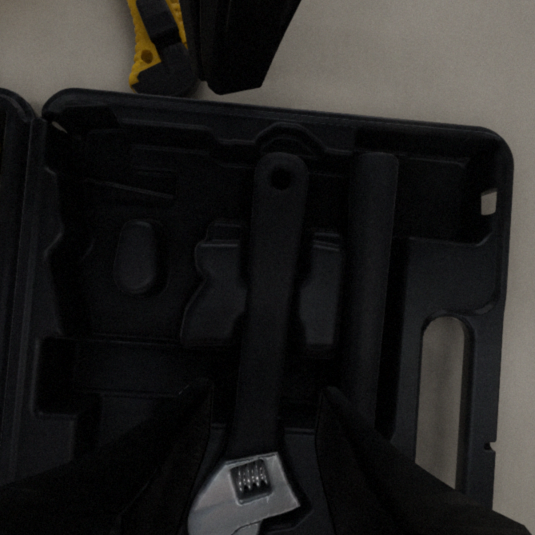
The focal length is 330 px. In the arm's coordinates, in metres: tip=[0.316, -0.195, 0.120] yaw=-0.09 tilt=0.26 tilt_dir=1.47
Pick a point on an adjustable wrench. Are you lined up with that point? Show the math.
Adjustable wrench: pixel (223, 513)
Going straight down, the gripper lands at: (265, 380)
Error right in the picture ≈ -0.014 m
Error up in the picture ≈ -0.058 m
Picture right, in the arm's axes = (cos(yaw), sin(yaw)) = (cos(-0.09), sin(-0.09)) = (0.996, -0.090)
Picture up, in the arm's axes = (-sin(yaw), cos(yaw)) = (0.090, 0.996)
Move = error right × picture right + error up × picture up = -0.014 × (0.996, -0.090) + (-0.058) × (0.090, 0.996) = (-0.019, -0.057) m
Target = tip + move = (0.316, -0.195) + (-0.019, -0.057) = (0.297, -0.252) m
Distance to move = √((-0.019)² + (-0.057)²) = 0.060 m
Lined up (within 0.02 m)? 0.060 ≥ 0.02, so no
